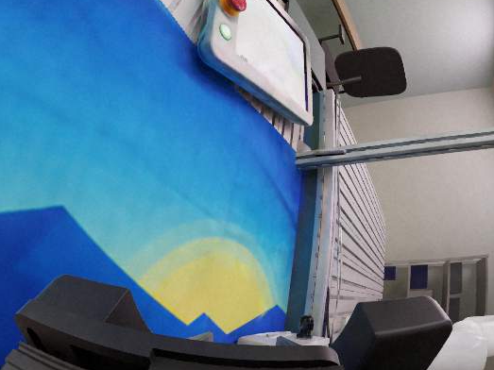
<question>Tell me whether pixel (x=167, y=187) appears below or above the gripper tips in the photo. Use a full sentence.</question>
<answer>Pixel (x=167, y=187) appears above the gripper tips in the photo.</answer>
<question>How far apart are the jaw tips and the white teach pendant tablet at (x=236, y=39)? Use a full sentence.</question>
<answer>The gap between the jaw tips and the white teach pendant tablet is about 13.9 inches.</answer>
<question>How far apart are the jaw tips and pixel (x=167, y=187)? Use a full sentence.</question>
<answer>The gap between the jaw tips and pixel (x=167, y=187) is about 7.3 inches.</answer>
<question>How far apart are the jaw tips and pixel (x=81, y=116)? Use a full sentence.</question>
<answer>The gap between the jaw tips and pixel (x=81, y=116) is about 8.5 inches.</answer>
